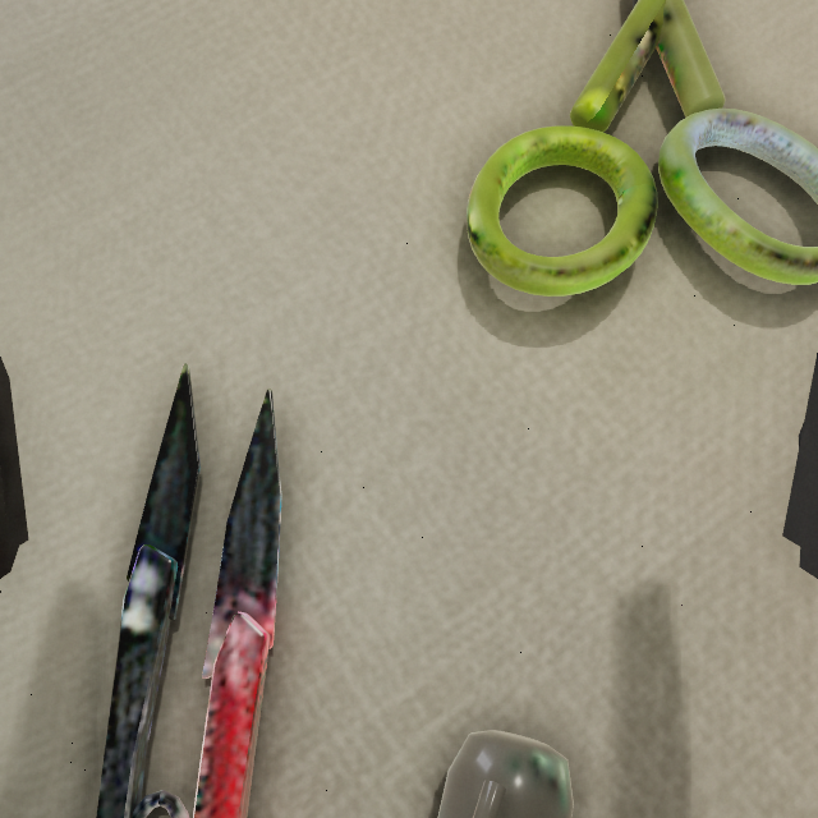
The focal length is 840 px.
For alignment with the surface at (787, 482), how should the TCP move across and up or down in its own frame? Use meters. The alignment correction needed for the surface at (787, 482) in the gripper's own frame is 0.06 meters to the right and 0.03 meters down.
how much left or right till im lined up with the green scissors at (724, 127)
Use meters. Measured left/right from the fingertips, the green scissors at (724, 127) sits 0.05 meters to the right.
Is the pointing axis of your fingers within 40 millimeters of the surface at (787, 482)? no
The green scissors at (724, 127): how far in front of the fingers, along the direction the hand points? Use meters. The approach depth from the fingertips to the green scissors at (724, 127) is about 0.07 meters.
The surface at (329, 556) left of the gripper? yes
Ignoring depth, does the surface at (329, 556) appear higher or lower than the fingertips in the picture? The surface at (329, 556) is lower in the picture.
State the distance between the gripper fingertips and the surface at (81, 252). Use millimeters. The gap between the jaw tips and the surface at (81, 252) is about 86 millimeters.
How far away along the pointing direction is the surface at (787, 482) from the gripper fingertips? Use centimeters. Ignoring sideways offset, the surface at (787, 482) is ahead of the fingertips along the approach axis by 4 centimeters.
